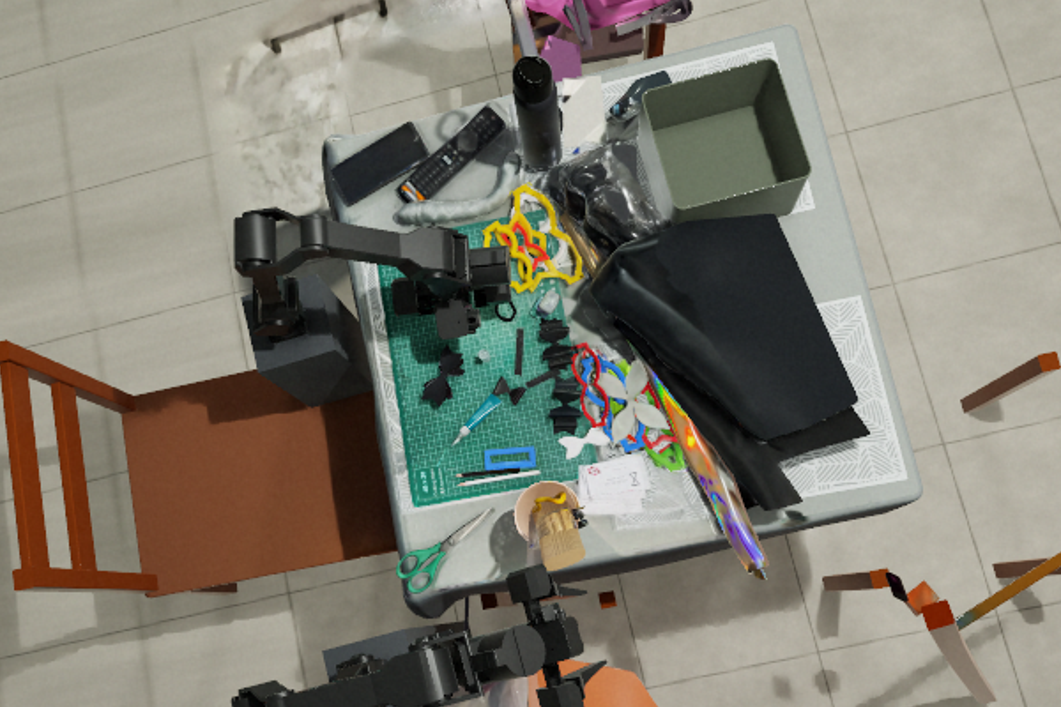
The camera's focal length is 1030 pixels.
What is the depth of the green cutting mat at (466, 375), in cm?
169.7
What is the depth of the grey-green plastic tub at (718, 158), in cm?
157.1
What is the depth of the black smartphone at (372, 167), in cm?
175.5
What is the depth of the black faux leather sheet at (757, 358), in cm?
155.6
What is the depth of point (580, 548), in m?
1.33
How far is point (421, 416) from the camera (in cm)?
169.9
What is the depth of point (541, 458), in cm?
165.9
